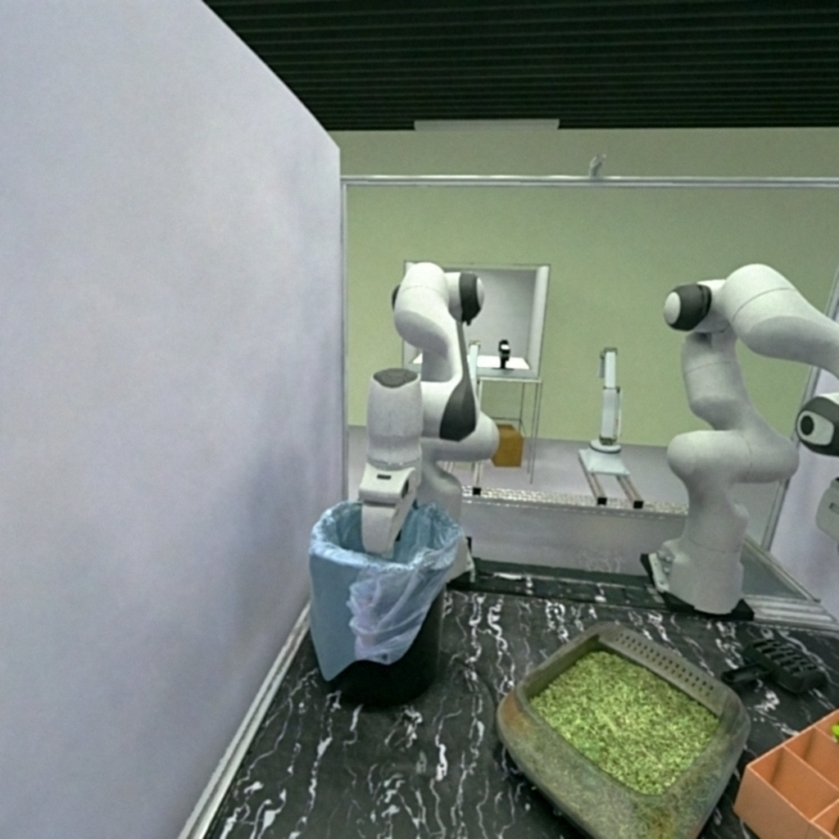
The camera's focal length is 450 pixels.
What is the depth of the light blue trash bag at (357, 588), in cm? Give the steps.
True size: about 20.9 cm
Edges: (311, 588), (440, 588)
Size in pixels = 440 - 311 = 129 px
Distance from the camera = focal length * true size / size in pixels = 450 * 20.9 / 129 = 72.9 cm
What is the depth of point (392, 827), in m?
0.58
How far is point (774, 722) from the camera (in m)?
0.75
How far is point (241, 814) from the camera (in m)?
0.59
